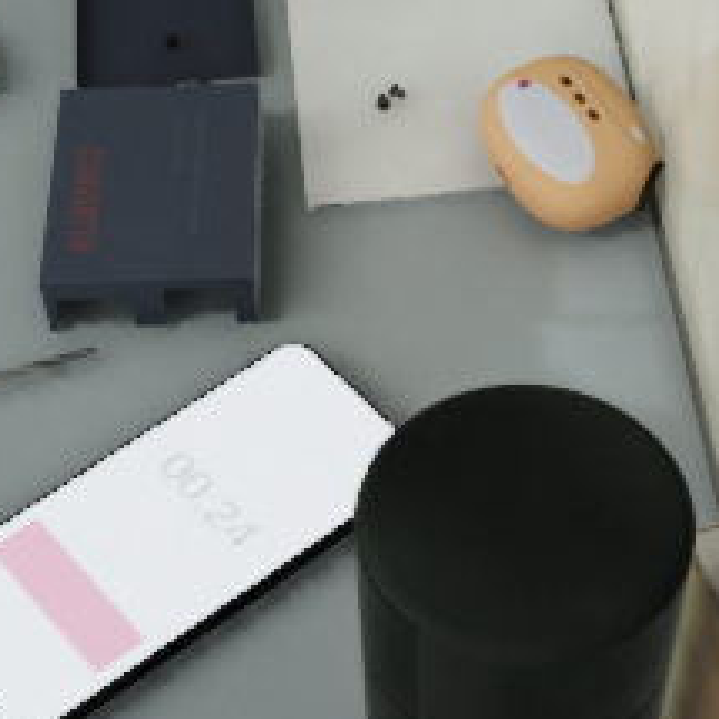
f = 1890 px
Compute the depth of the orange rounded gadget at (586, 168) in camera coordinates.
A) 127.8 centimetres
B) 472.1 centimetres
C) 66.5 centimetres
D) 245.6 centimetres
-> C
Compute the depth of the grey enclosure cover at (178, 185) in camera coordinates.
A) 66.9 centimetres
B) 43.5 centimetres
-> A
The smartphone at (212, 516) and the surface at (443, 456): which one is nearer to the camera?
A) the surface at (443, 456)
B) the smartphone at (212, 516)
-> A
